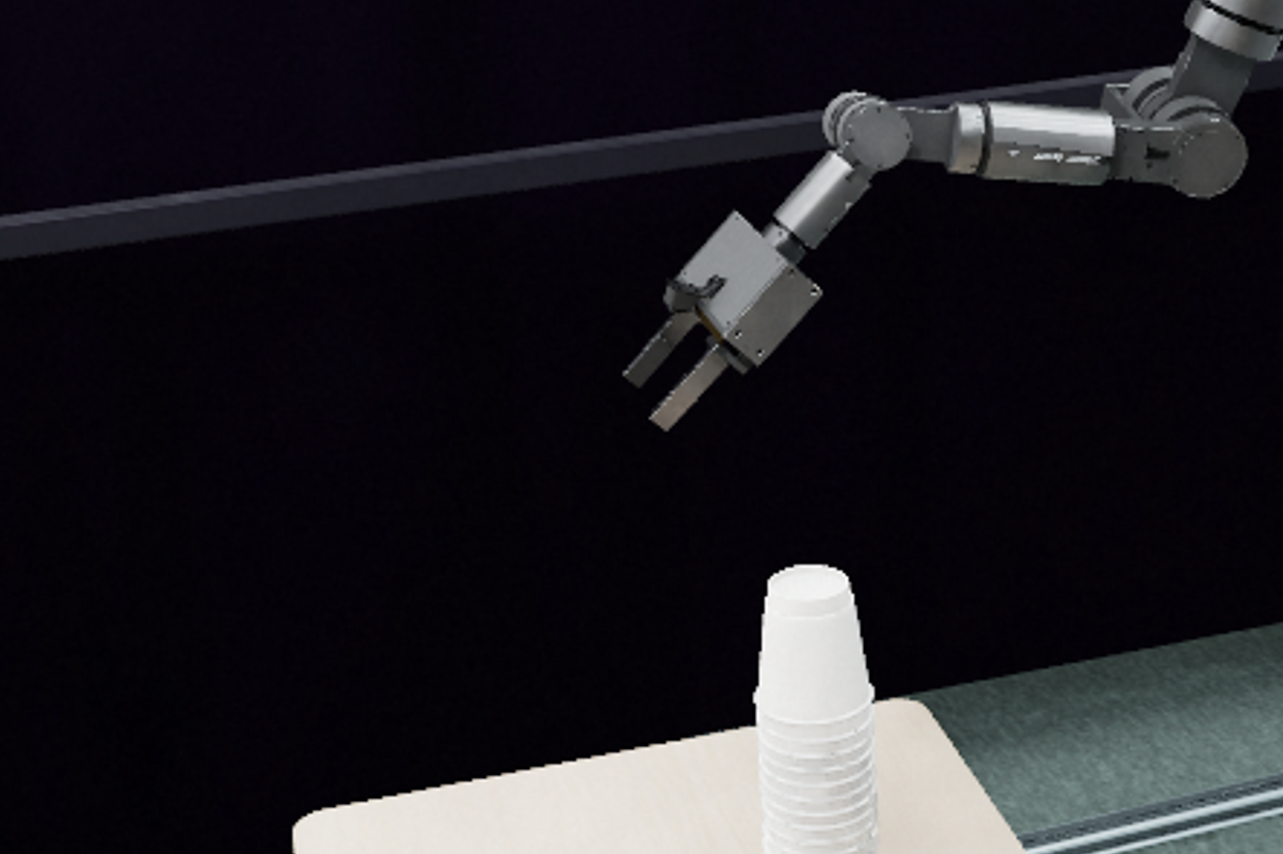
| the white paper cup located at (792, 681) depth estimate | 1.5 meters. |
